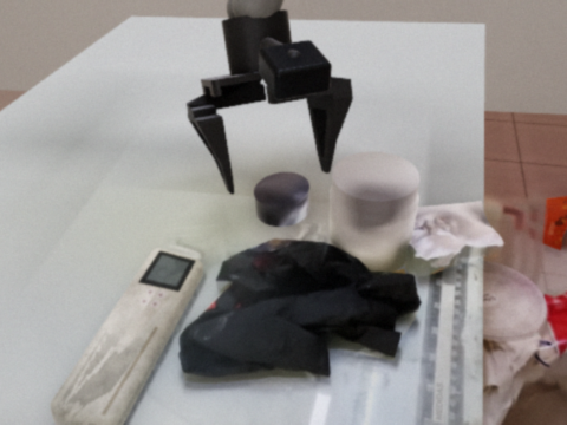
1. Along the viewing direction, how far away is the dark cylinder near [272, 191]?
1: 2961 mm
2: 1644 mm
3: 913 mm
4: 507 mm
4: 507 mm
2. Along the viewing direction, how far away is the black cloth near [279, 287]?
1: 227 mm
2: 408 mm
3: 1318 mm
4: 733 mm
2: 408 mm
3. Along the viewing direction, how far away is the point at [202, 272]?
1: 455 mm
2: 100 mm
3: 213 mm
1: 455 mm
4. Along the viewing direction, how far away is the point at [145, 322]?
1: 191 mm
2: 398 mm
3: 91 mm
2: 398 mm
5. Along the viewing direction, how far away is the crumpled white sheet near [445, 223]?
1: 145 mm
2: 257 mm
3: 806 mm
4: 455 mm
4: 455 mm
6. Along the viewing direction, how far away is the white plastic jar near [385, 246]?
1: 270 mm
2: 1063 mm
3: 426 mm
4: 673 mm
3: 426 mm
